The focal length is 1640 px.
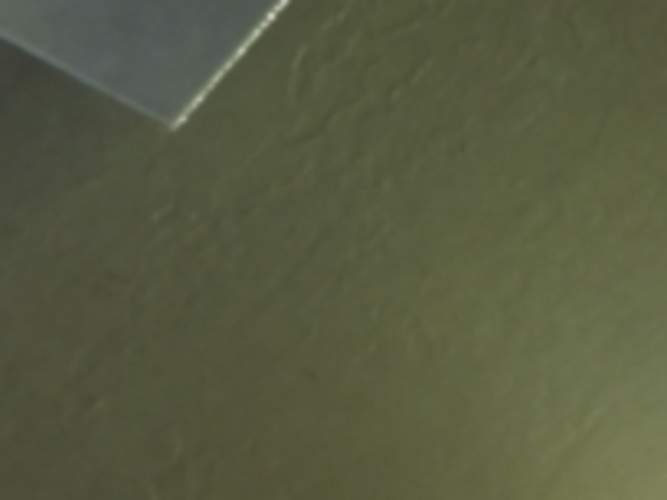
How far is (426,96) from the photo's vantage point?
0.372 metres

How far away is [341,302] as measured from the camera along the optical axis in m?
0.406

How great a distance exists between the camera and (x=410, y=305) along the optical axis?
414 millimetres

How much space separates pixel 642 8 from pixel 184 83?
10.6 cm

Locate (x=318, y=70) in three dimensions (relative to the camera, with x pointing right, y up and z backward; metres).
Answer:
(-0.003, 0.039, -0.358)

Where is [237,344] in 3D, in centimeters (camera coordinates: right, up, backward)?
(-2.4, -2.3, -40.5)

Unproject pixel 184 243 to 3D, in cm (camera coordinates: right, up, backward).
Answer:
(-3.4, 0.1, -37.9)

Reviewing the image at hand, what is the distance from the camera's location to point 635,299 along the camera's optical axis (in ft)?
1.436

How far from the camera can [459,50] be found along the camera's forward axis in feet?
1.203

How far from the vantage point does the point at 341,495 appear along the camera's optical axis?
17.88 inches

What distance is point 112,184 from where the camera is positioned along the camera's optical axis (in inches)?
14.23

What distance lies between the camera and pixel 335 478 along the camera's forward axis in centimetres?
44.9

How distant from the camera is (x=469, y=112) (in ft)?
1.244
